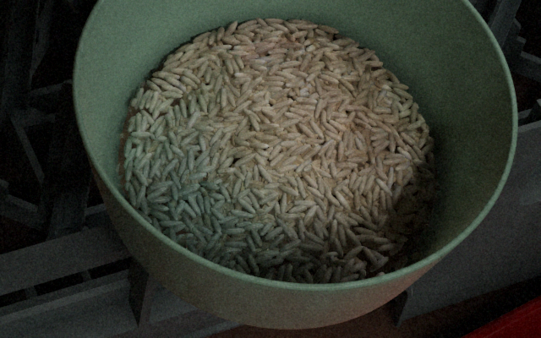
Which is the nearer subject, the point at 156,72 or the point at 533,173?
the point at 156,72

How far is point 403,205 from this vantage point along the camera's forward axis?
525 mm

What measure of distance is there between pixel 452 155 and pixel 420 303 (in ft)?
0.445

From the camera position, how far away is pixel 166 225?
515 mm

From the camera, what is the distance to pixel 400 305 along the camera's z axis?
652 mm

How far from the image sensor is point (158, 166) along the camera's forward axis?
0.521 meters

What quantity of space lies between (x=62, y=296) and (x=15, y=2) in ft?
0.333

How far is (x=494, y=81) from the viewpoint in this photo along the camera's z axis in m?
0.512

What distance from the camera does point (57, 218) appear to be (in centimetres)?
62.3

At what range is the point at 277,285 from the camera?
46.2 cm

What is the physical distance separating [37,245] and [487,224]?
6.72 inches

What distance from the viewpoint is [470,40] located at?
20.47 inches

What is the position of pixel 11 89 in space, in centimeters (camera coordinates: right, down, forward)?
(-9.0, -2.7, 65.0)

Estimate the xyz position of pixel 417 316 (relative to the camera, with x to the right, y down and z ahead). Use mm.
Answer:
(52, 52, 666)

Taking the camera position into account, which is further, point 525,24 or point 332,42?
point 525,24

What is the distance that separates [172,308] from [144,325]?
1.1cm

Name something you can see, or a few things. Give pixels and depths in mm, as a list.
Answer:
- rice grains (300, 195): 520 mm

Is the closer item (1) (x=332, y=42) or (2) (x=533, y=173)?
(1) (x=332, y=42)
